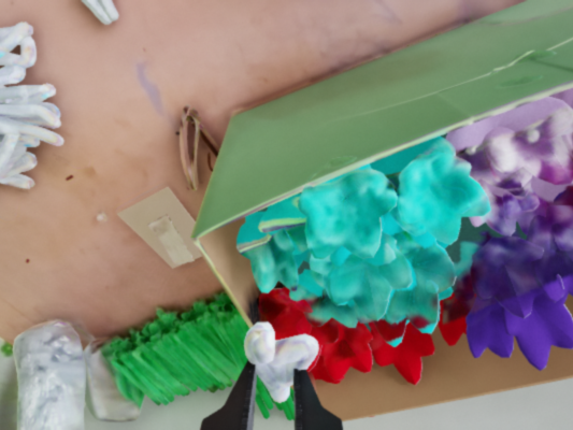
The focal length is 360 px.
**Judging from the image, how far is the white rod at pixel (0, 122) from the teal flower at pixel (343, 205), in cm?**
23.9

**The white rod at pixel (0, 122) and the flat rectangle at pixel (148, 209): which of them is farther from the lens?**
flat rectangle

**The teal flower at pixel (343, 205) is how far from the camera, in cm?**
13.4

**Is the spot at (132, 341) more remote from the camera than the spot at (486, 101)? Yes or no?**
yes

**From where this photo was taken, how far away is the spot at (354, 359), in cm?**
22.3

